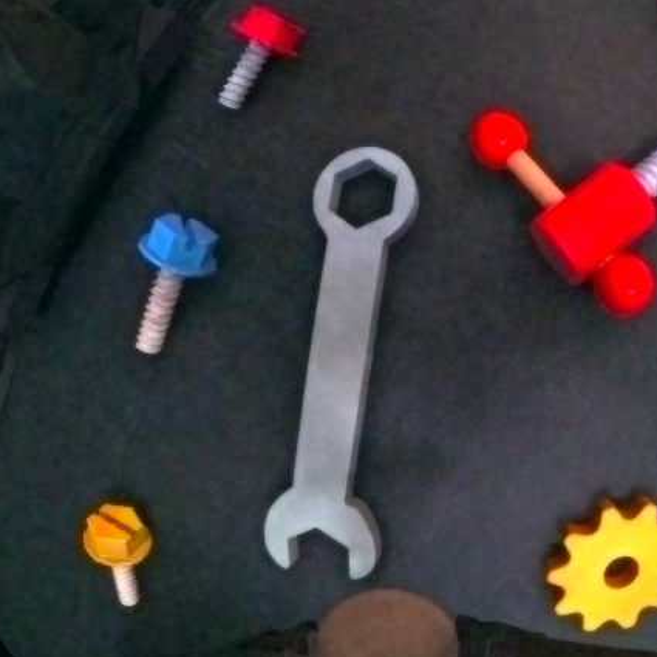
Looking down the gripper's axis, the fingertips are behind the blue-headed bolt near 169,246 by 0.044m.
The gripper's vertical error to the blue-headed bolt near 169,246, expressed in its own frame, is 0.111m up.
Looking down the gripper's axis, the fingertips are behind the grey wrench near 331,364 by 0.051m.
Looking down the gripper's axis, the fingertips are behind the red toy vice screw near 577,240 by 0.017m.
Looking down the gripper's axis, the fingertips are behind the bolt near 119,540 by 0.058m.
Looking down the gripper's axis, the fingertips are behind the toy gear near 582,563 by 0.032m.
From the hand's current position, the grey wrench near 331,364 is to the left.
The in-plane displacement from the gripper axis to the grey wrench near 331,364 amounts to 0.019m to the left and 0.070m up.
